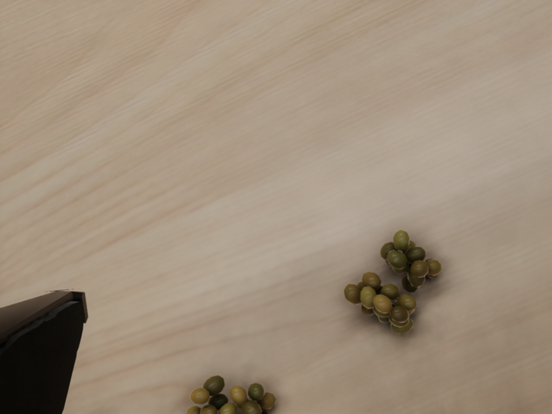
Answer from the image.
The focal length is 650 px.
Query: Estimate, in the real 3D scene, the distance from the spot at pixel x=26, y=237 to the spot at pixel x=95, y=78. Reply in plain English.
Result: Going straight from the spot at pixel x=26, y=237 to the spot at pixel x=95, y=78 covers 0.058 m.
Query: Quick check: how far is the spot at pixel x=223, y=252 from the spot at pixel x=247, y=354? Reply in plain English.
Result: Measured point to point, the spot at pixel x=223, y=252 and the spot at pixel x=247, y=354 are 0.029 m apart.
Query: Which is farther out, the spot at pixel x=95, y=78 or the spot at pixel x=247, y=354? Reply in plain English.
Result: Between the spot at pixel x=95, y=78 and the spot at pixel x=247, y=354, the greater distance from the camera belongs to the spot at pixel x=95, y=78.
Query: Given the spot at pixel x=539, y=230 and the spot at pixel x=26, y=237, return the one closer to the camera. Reply in plain English.
Result: Looking at the spot at pixel x=539, y=230 and the spot at pixel x=26, y=237, the camera sits closer to the spot at pixel x=539, y=230.
Query: Along the viewing direction, how far away is the spot at pixel x=468, y=178? Reply in plain English.
Result: Along the camera's viewing axis, the spot at pixel x=468, y=178 is 0.168 m out.
Query: Work out how far the spot at pixel x=222, y=280 is from the camera's viewpoint. Reply in plain English.
Result: The distance from the camera to the spot at pixel x=222, y=280 is 0.174 m.
Query: The spot at pixel x=223, y=252 — depth? Reply in plain English.
Result: The spot at pixel x=223, y=252 appears at a camera distance of 0.178 m.
